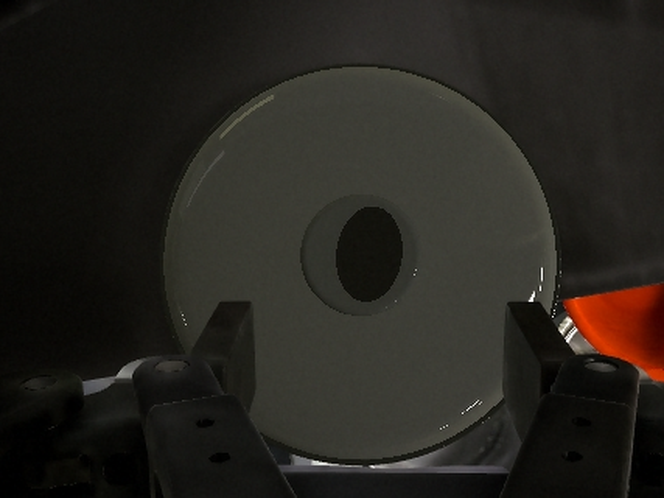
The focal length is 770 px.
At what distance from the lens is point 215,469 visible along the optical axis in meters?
0.082

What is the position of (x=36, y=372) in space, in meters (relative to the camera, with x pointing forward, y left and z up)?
(0.119, 0.045, -0.019)

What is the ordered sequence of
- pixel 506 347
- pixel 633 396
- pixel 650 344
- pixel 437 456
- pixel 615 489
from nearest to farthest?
1. pixel 615 489
2. pixel 633 396
3. pixel 506 347
4. pixel 650 344
5. pixel 437 456

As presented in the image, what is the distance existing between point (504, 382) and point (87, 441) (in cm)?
8.8

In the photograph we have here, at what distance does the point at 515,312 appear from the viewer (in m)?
0.153

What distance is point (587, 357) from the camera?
0.400 ft

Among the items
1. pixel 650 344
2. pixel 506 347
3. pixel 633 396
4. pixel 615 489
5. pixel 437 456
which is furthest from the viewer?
pixel 437 456

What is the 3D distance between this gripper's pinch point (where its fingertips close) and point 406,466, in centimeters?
44.3

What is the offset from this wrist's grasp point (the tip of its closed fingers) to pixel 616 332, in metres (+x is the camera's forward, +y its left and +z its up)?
(0.202, -0.130, -0.021)

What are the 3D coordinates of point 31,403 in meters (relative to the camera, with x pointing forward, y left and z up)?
(0.108, 0.042, -0.022)

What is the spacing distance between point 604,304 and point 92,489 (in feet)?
1.044

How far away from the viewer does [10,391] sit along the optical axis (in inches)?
4.43

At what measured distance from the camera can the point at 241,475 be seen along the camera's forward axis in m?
0.081

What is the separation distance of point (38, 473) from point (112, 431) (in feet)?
0.039

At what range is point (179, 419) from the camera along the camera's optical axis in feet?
0.307

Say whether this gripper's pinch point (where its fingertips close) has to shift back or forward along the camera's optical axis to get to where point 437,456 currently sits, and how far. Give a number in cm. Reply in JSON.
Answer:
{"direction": "forward", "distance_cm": 41.6}

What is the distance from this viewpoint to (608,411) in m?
0.093

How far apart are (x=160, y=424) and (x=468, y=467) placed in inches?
1.50

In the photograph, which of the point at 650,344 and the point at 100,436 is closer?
the point at 100,436

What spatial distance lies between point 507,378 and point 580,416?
66mm

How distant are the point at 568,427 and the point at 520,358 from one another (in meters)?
0.056

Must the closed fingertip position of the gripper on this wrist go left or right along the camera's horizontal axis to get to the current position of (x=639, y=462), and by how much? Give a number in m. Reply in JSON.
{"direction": "right", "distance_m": 0.037}

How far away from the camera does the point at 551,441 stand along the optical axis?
8.6cm

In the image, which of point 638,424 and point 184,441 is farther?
point 638,424

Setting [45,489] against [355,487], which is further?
[45,489]

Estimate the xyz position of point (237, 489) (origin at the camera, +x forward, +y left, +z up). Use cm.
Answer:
(7.8, 1.0, -2.4)

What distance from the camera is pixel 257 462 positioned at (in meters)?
0.083
